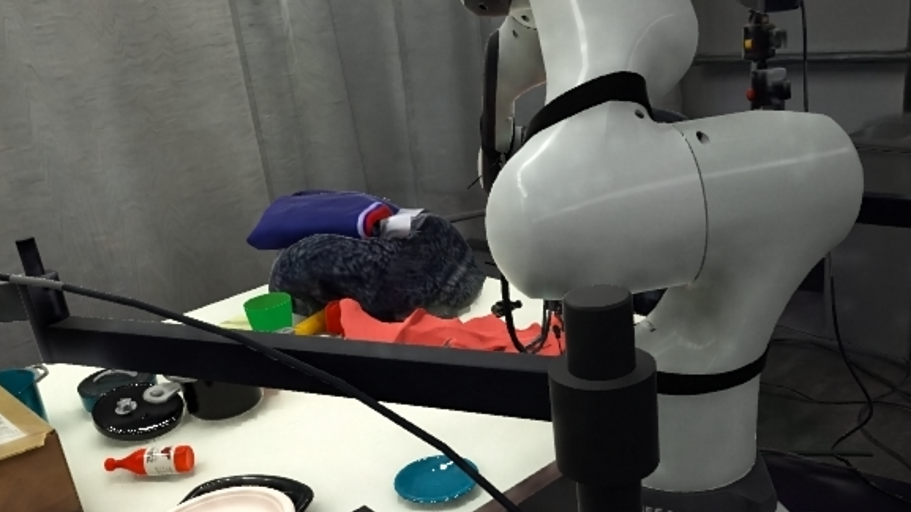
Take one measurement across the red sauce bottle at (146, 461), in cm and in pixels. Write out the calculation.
True span ~ 11.2 cm
Edge pixels: (104, 465), (194, 458)
Span in the image = sqrt((194 - 104)**2 + (465 - 458)**2) = 90 px
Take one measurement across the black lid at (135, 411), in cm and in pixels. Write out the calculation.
True span ~ 12.3 cm
Edge pixels: (91, 414), (184, 409)
Span in the image = sqrt((184 - 91)**2 + (414 - 409)**2) = 93 px
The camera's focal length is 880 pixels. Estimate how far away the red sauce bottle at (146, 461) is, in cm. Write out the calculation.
Depth = focal length * true span / span in the image = 880 * 11.2 / 90 = 109.5 cm
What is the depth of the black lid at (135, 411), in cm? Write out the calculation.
Depth = focal length * true span / span in the image = 880 * 12.3 / 93 = 116.4 cm
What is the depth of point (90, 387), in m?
1.309
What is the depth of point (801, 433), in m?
2.454
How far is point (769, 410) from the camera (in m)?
2.594
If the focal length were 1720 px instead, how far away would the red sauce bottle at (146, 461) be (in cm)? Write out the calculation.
Depth = focal length * true span / span in the image = 1720 * 11.2 / 90 = 214.0 cm
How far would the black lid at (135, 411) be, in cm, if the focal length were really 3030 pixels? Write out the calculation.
Depth = focal length * true span / span in the image = 3030 * 12.3 / 93 = 400.7 cm
